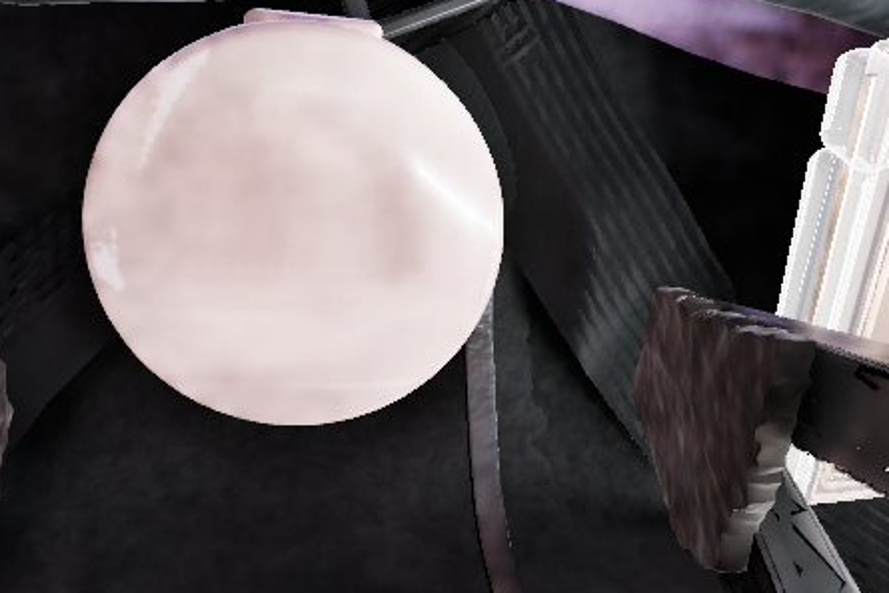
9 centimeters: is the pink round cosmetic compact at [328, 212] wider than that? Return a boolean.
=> False
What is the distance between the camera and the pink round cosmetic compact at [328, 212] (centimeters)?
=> Around 11.2 centimeters
